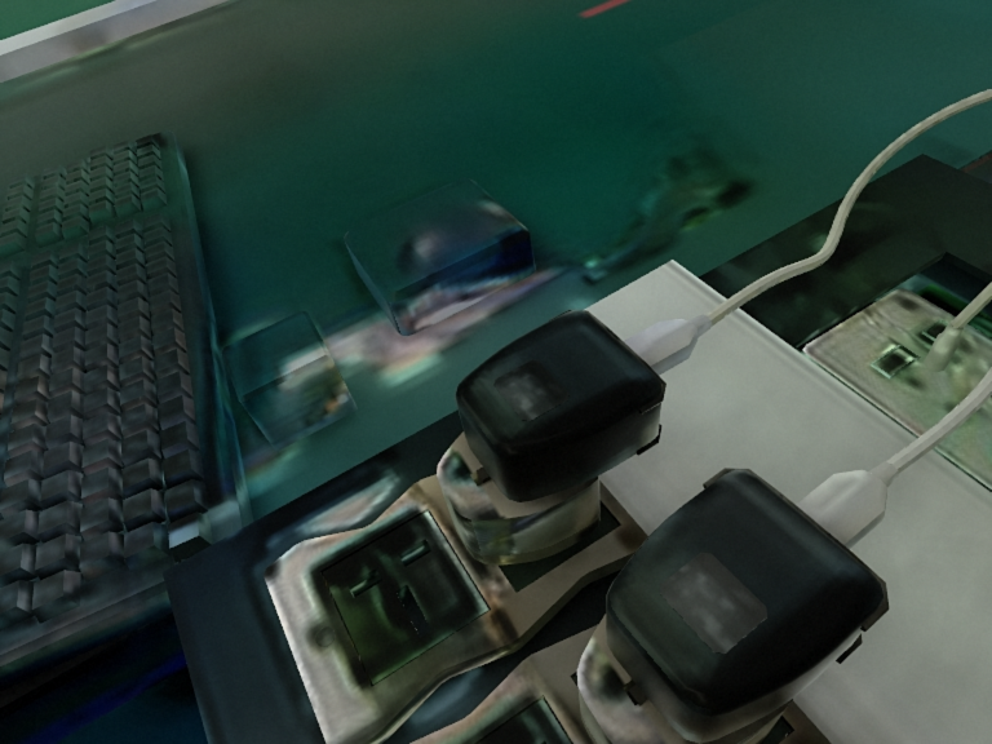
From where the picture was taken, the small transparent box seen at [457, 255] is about fifteen inches away.
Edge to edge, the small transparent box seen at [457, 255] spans four inches.
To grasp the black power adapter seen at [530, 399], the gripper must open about two inches.
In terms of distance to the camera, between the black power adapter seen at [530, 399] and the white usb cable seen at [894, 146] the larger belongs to the white usb cable.
